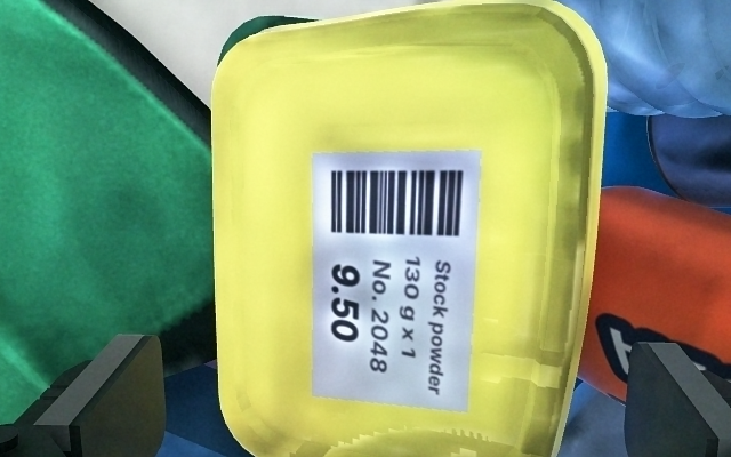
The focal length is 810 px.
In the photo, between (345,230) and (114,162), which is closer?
(345,230)

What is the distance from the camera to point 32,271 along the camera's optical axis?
0.616 feet

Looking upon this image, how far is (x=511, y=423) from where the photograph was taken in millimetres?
148

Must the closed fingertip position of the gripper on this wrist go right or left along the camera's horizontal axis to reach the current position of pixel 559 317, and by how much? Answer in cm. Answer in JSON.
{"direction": "right", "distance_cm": 2.8}

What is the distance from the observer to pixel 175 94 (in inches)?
7.56

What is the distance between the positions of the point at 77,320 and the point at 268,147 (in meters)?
0.07

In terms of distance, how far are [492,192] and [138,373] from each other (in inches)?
2.66

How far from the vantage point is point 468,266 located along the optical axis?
0.14 metres

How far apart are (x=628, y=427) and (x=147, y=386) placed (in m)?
0.09

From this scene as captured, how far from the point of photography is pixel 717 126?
0.18 m

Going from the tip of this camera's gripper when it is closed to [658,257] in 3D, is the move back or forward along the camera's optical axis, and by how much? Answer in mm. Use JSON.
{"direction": "forward", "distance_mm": 21}

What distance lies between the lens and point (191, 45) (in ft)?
0.72

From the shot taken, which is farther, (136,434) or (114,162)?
(114,162)

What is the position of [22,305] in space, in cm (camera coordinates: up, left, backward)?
(-1.8, 7.9, -18.7)

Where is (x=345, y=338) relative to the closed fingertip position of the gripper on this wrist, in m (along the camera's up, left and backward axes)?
(0.006, 0.009, -0.004)

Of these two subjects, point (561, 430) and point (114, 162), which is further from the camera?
point (114, 162)

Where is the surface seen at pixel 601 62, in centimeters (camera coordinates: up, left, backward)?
(2.7, -3.8, -13.1)

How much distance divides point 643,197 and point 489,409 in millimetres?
78

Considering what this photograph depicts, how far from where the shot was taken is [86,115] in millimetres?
190

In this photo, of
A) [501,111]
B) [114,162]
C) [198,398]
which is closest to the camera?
[501,111]

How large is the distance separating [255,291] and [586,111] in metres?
0.07

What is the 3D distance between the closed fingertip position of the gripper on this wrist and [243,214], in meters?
0.04

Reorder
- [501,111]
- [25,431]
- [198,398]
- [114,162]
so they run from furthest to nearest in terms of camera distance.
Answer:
[198,398]
[114,162]
[501,111]
[25,431]

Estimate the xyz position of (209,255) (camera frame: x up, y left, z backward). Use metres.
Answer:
(-0.006, 0.037, -0.193)

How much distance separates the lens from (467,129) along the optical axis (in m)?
0.14

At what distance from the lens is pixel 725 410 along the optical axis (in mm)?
115

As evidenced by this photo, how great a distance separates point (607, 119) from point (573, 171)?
0.329 ft
